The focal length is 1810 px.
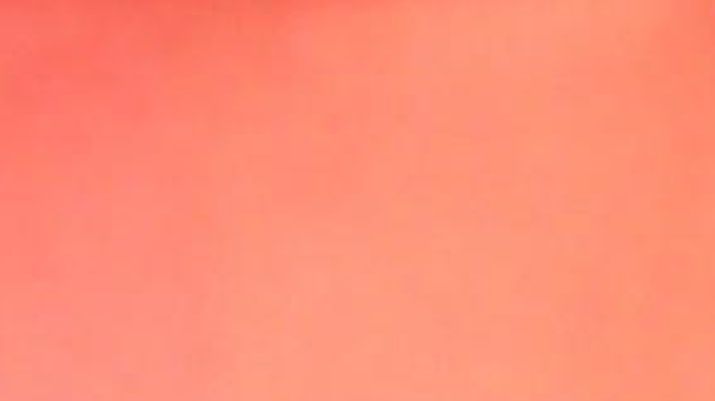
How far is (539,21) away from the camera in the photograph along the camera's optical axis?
0.473 ft

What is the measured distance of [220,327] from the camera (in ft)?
0.507

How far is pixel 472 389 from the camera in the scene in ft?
0.519

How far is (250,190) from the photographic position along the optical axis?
0.149 metres

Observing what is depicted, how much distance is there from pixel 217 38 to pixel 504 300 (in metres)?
0.034

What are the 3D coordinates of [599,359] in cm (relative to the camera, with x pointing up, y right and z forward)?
(-1.4, 2.1, 15.8)

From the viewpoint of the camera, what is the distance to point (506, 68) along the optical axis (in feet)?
0.478

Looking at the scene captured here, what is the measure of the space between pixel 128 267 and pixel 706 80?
0.050m

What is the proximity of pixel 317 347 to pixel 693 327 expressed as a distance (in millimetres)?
32

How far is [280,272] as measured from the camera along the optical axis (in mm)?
152

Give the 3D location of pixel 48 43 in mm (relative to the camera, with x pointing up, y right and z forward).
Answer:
(12, -25, 143)

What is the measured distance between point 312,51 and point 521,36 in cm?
1.7

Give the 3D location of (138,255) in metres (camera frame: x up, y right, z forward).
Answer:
(-0.005, -0.018, 0.151)

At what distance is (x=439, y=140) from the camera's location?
0.148m

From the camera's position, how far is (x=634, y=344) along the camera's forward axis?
0.157 m

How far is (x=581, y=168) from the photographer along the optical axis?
15.0 cm
